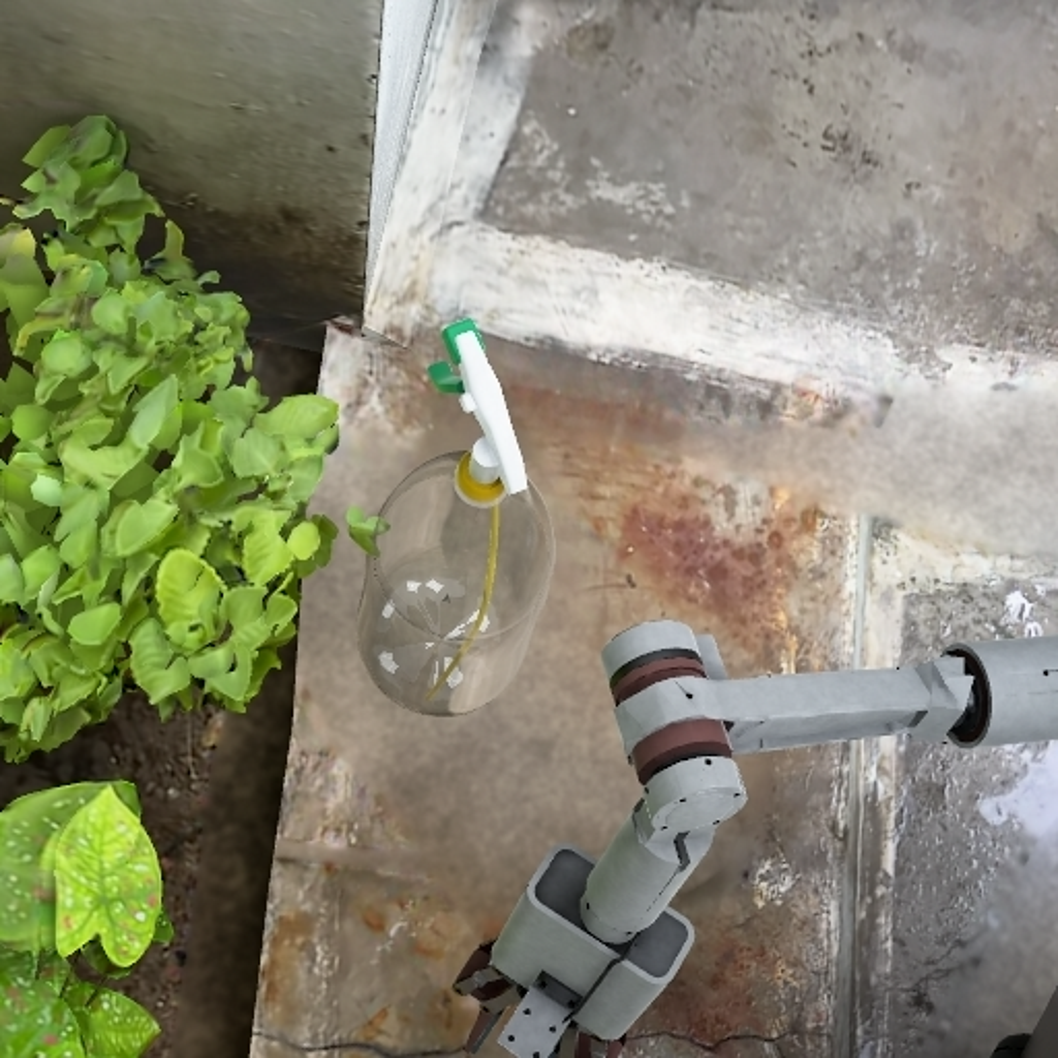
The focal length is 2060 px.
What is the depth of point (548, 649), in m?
1.49
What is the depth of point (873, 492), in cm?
156.1
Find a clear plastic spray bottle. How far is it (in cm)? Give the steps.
Pixel: (443, 594)
Endpoints: (366, 559), (541, 611)
Apparent size = sqrt((541 - 366)^2 + (611 - 559)^2) = 183 px
Real size ≈ 11.4 cm
Distance from the camera = focal length * real size / apparent size = 2060 * 11.4 / 183 = 128.3 cm
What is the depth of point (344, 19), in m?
1.14
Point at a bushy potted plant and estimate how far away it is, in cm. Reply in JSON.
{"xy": [114, 406], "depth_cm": 121.1}
